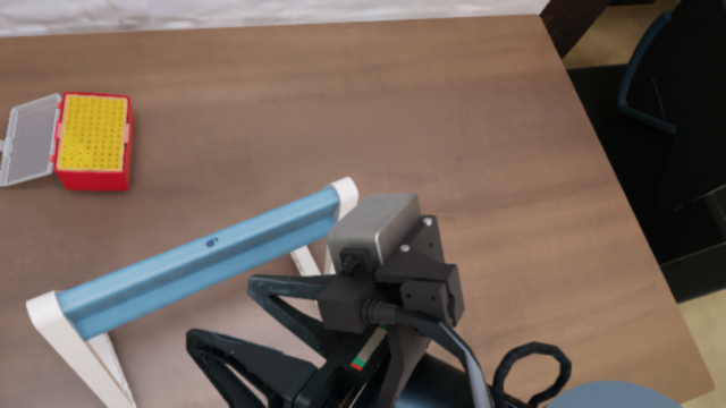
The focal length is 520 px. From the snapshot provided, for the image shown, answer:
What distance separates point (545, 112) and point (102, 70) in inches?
30.96

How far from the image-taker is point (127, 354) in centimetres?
66.0

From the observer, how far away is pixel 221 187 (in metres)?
0.78

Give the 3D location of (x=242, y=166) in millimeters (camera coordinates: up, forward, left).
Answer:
(58, 801, 186)

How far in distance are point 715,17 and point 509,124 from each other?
48.1 centimetres

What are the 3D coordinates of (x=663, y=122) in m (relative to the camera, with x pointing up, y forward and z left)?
(0.182, 1.165, -0.672)

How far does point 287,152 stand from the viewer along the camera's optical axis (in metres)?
0.83

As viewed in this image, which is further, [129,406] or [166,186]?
[166,186]

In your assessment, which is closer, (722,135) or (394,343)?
(394,343)

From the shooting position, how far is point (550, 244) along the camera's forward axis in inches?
35.46

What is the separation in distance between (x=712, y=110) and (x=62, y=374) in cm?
123.5

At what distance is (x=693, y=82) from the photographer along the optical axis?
1.10 meters

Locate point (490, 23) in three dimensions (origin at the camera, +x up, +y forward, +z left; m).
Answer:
(0.372, 1.070, -0.263)

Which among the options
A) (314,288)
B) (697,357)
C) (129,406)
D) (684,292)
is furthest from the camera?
(684,292)

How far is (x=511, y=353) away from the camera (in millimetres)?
205

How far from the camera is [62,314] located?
0.41 metres

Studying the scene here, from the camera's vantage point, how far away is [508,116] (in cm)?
98.7

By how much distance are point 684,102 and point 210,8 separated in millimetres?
988

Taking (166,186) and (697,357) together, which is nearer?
(166,186)

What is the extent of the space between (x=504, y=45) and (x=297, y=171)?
529 millimetres

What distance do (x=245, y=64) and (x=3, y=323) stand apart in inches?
20.08

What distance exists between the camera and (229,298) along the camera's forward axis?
2.363ft

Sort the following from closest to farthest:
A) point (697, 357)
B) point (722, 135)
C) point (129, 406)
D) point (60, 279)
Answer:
point (129, 406)
point (60, 279)
point (697, 357)
point (722, 135)
